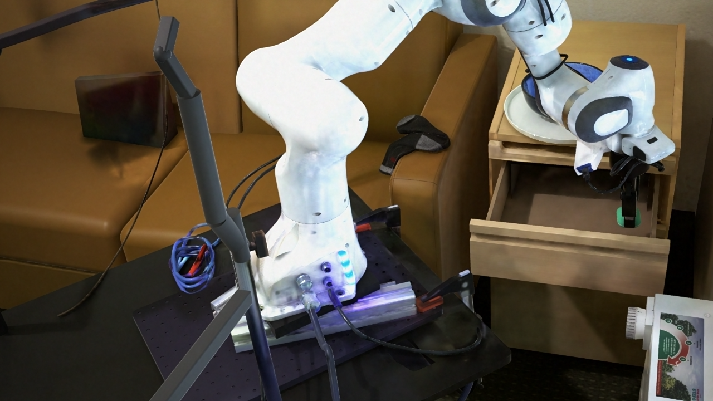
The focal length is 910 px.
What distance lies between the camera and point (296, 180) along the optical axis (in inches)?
53.92

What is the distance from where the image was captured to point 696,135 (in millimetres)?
2477

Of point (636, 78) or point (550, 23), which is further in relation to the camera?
point (636, 78)

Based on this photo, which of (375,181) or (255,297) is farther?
(375,181)

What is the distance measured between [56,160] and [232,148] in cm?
49.3

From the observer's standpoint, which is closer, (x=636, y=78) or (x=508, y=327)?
(x=636, y=78)

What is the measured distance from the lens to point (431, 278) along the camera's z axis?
1604 mm

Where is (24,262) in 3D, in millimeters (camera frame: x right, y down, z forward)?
(-914, 171, 2506)

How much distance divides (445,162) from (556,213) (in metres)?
0.273

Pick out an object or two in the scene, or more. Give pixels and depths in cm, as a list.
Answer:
- cord (448,352): 144.6 cm
- dark grey socks (408,125): 206.4 cm

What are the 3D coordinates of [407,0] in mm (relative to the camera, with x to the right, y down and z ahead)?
(74, -291, 1321)

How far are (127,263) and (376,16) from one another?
0.732 m

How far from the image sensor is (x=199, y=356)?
1.032 meters

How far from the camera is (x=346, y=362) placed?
1464 millimetres

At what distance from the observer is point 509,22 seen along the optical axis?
148.2cm

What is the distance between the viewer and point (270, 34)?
247.4 cm

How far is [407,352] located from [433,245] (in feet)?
1.795

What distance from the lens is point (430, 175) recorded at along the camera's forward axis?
1.914 metres
